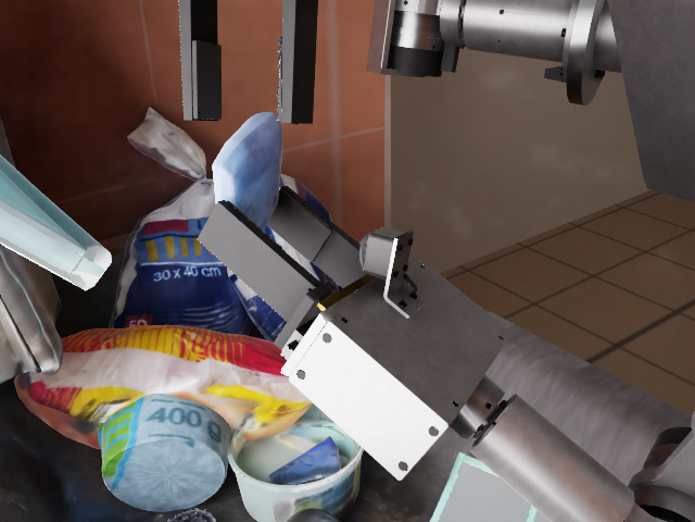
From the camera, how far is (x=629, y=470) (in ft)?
1.842

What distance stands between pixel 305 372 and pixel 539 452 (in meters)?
0.132

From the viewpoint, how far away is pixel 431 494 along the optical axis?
65.3 cm

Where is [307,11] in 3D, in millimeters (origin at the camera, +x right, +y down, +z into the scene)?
(-23, -142, 387)

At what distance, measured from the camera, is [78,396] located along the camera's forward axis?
629mm

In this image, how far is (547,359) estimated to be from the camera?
660 millimetres

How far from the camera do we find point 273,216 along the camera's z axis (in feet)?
1.491

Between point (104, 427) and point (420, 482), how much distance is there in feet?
0.998

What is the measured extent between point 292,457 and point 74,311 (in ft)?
1.224

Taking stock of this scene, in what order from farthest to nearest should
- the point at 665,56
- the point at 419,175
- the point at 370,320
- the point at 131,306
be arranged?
1. the point at 419,175
2. the point at 131,306
3. the point at 665,56
4. the point at 370,320

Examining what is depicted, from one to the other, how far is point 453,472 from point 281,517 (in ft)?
0.515

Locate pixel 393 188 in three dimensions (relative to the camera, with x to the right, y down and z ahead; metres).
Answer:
(0.158, -0.248, 2.333)

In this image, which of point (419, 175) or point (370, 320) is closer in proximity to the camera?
point (370, 320)

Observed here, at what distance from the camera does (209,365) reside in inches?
24.59

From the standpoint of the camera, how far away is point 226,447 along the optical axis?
2.066ft

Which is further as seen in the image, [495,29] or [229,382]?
[495,29]

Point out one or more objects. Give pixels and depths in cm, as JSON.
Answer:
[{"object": "light blue tub", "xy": [156, 465], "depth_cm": 60.4}]

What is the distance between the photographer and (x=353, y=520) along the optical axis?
2.065ft
